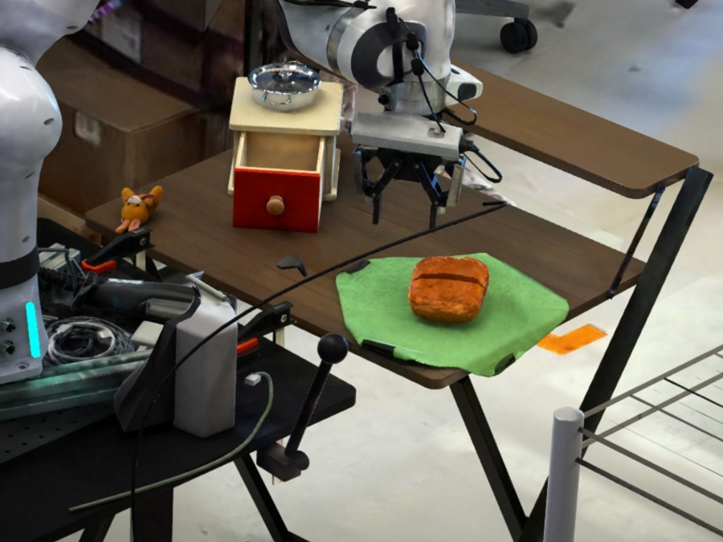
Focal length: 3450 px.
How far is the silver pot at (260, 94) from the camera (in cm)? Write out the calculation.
Physical size ≈ 8.7 cm
Edge pixels: (250, 86), (312, 103)
Apparent size = √((312 − 250)² + (103 − 86)²) = 64 px
Distance = focal length × physical size / apparent size = 3450 × 8.7 / 64 = 469.0 cm
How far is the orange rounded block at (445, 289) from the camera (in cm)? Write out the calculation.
Physical size ≈ 9.9 cm
Edge pixels: (408, 288), (485, 291)
Apparent size = √((485 − 408)² + (291 − 288)²) = 77 px
Distance = focal length × physical size / apparent size = 3450 × 9.9 / 77 = 443.6 cm
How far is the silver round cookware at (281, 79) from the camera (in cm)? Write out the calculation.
Physical size ≈ 9.8 cm
Edge pixels: (249, 79), (320, 79)
Apparent size = 320 − 249 = 71 px
Distance = focal length × physical size / apparent size = 3450 × 9.8 / 71 = 476.2 cm
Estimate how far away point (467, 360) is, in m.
4.335
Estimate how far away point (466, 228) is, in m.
4.662
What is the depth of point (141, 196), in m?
4.615
